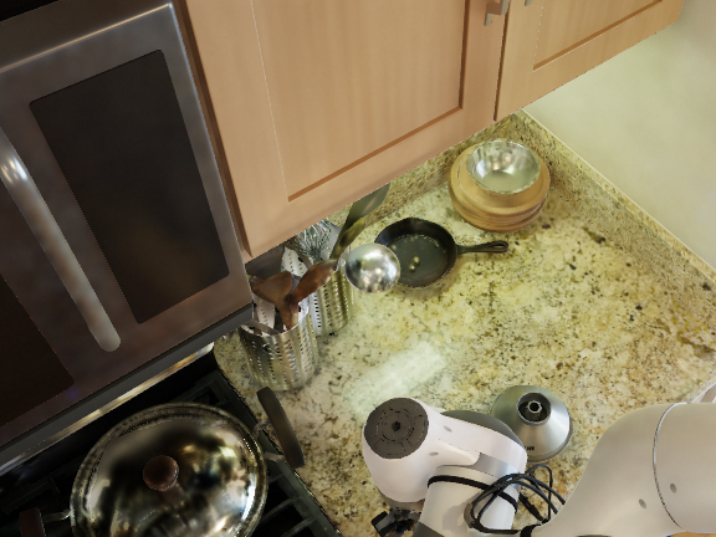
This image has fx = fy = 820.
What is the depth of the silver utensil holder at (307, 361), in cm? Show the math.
Real size: about 11.5 cm
Edges: (246, 359), (315, 337)
Size in the image = sqrt((315 - 246)^2 + (359 - 337)^2) = 72 px
Depth = focal length * real size / size in the image = 820 * 11.5 / 72 = 131.0 cm
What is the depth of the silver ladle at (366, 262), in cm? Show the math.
Real size: about 8.5 cm
Edges: (353, 249), (391, 287)
Size in the image = sqrt((391 - 353)^2 + (287 - 249)^2) = 54 px
Depth = focal length * real size / size in the image = 820 * 8.5 / 54 = 129.1 cm
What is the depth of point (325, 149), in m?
0.885
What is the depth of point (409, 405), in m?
0.862
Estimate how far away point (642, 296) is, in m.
1.521
